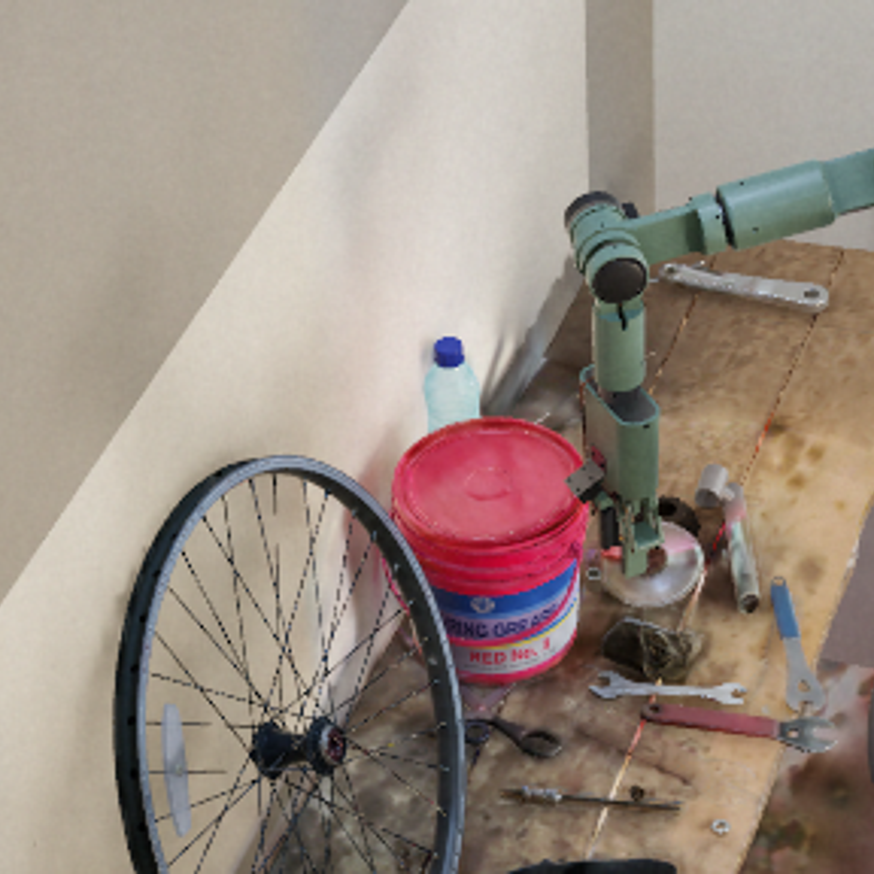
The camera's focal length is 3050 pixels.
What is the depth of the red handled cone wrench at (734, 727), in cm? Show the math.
Physical size ≈ 16.8 cm
Edges: (643, 719), (812, 734)
Apparent size = sqrt((812 - 643)^2 + (734 - 719)^2) = 170 px
Distance = focal length * physical size / apparent size = 3050 * 16.8 / 170 = 301.4 cm
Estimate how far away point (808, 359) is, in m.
3.463
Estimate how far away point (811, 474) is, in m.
3.311
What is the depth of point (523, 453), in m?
3.057
